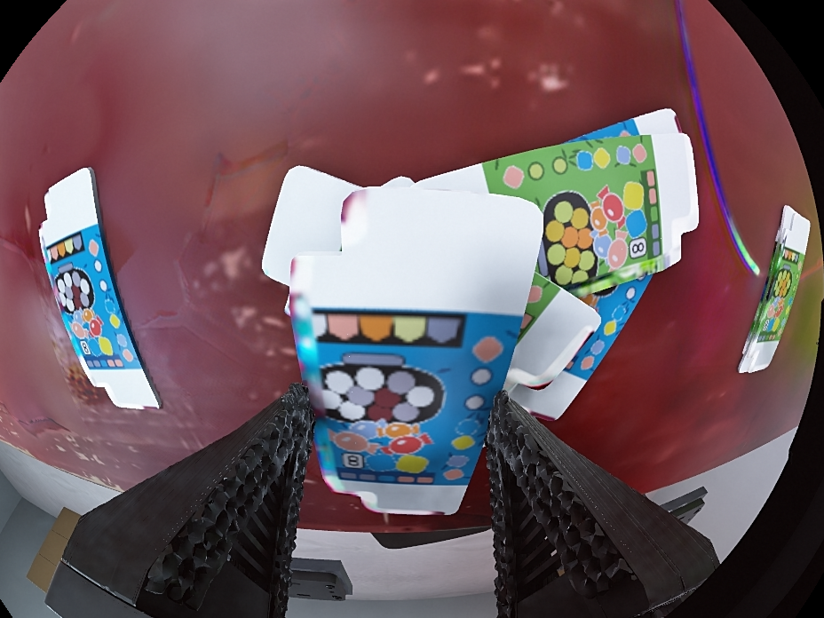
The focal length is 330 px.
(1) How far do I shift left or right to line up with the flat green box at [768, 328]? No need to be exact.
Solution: 0.28 m to the right, roughly.
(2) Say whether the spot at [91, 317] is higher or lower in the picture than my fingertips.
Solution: In the picture, the spot at [91, 317] appears higher than the fingertips.
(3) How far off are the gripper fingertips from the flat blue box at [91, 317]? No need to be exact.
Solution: Around 0.17 m to the flat blue box at [91, 317].
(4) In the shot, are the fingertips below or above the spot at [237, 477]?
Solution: In the shot, the fingertips are above the spot at [237, 477].
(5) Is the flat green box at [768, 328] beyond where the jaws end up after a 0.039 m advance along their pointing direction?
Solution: yes
